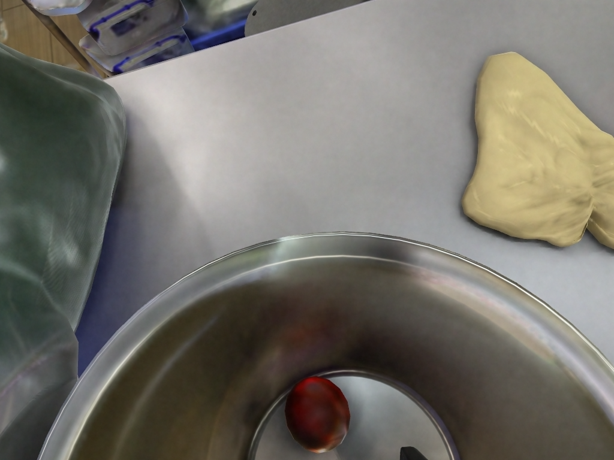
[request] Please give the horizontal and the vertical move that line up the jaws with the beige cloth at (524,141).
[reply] 11.4 cm to the right; 5.8 cm up
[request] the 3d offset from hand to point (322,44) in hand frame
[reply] 1.2 cm to the right; 11.2 cm up; 23.1 cm forward
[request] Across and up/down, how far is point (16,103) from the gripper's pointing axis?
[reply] 11.2 cm to the left; 7.8 cm up
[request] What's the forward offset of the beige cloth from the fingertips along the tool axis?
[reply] 15.8 cm
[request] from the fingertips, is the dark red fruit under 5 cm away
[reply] no
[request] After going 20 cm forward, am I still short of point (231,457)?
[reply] no
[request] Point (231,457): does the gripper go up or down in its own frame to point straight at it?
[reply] down
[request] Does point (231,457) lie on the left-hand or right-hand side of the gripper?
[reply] left
